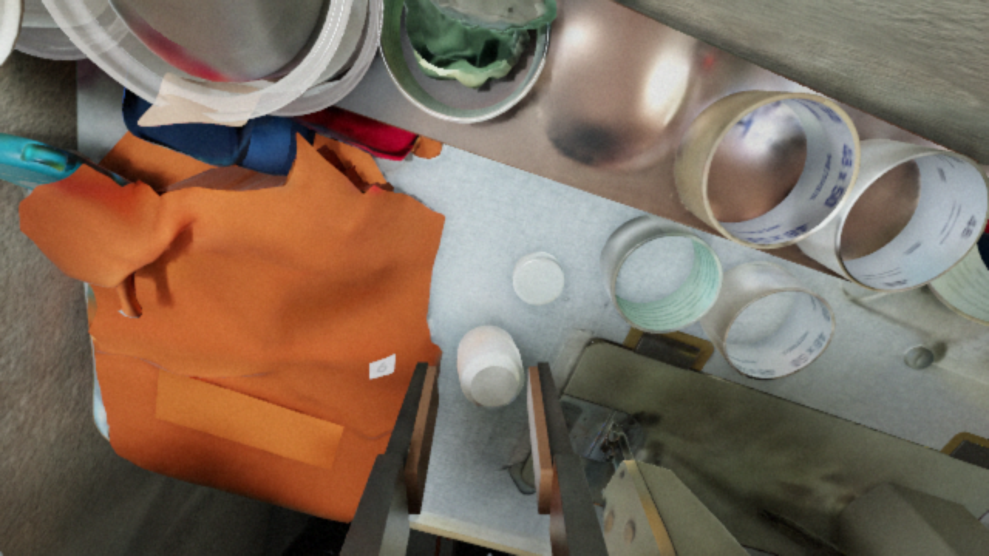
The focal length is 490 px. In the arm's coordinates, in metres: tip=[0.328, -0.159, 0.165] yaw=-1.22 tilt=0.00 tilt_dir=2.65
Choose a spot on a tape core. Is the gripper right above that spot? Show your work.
Tape core: pixel (679, 309)
Going straight down, the gripper lands at: (490, 204)
Error right in the image: about 0.150 m
Error up in the image: about -0.078 m
Image right, in the arm's axes = (cos(yaw), sin(yaw)) = (cos(-1.22), sin(-1.22)) = (0.344, -0.939)
Image up, in the arm's axes = (-sin(yaw), cos(yaw)) = (0.939, 0.344)
Move = error right * image right + error up * image up = 0.150 * (0.344, -0.939) + (-0.078) * (0.939, 0.344) = (-0.022, -0.168) m
New position = tip + move = (0.328, -0.159) + (-0.022, -0.168) = (0.306, -0.327) m
Length of the move = sqrt((-0.022)^2 + (-0.168)^2) = 0.169 m
Lined up (within 0.02 m)? 0.169 >= 0.02, so no
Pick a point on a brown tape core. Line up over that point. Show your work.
Brown tape core: pixel (839, 161)
Going straight down, the gripper lands at: (490, 204)
Error right in the image: about 0.193 m
Error up in the image: about 0.051 m
Image right, in the arm's axes = (cos(yaw), sin(yaw)) = (cos(-1.22), sin(-1.22)) = (0.344, -0.939)
Image up, in the arm's axes = (-sin(yaw), cos(yaw)) = (0.939, 0.344)
Move = error right * image right + error up * image up = 0.193 * (0.344, -0.939) + 0.051 * (0.939, 0.344) = (0.114, -0.164) m
New position = tip + move = (0.328, -0.159) + (0.114, -0.164) = (0.442, -0.323) m
Length of the move = sqrt(0.114^2 + (-0.164)^2) = 0.200 m
Lined up to begin with (within 0.02 m)? 0.200 >= 0.02, so no
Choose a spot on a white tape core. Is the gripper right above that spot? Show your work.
White tape core: pixel (965, 220)
Going straight down, the gripper lands at: (490, 204)
Error right in the image: about 0.272 m
Error up in the image: about 0.019 m, ignoring height (the point only appears below the landing spot because of the viewpoint)
Image right, in the arm's axes = (cos(yaw), sin(yaw)) = (cos(-1.22), sin(-1.22)) = (0.344, -0.939)
Image up, in the arm's axes = (-sin(yaw), cos(yaw)) = (0.939, 0.344)
Move = error right * image right + error up * image up = 0.272 * (0.344, -0.939) + 0.019 * (0.939, 0.344) = (0.111, -0.249) m
New position = tip + move = (0.328, -0.159) + (0.111, -0.249) = (0.439, -0.408) m
Length of the move = sqrt(0.111^2 + (-0.249)^2) = 0.273 m
Lined up (within 0.02 m)? 0.273 >= 0.02, so no
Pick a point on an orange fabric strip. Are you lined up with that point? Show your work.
Orange fabric strip: pixel (317, 448)
Going straight down, the gripper lands at: (490, 204)
Error right in the image: about -0.164 m
Error up in the image: about -0.233 m
Image right, in the arm's axes = (cos(yaw), sin(yaw)) = (cos(-1.22), sin(-1.22)) = (0.344, -0.939)
Image up, in the arm's axes = (-sin(yaw), cos(yaw)) = (0.939, 0.344)
Move = error right * image right + error up * image up = -0.164 * (0.344, -0.939) + (-0.233) * (0.939, 0.344) = (-0.275, 0.074) m
New position = tip + move = (0.328, -0.159) + (-0.275, 0.074) = (0.053, -0.085) m
Length of the move = sqrt((-0.275)^2 + 0.074^2) = 0.285 m
Lined up (within 0.02 m)? 0.285 >= 0.02, so no
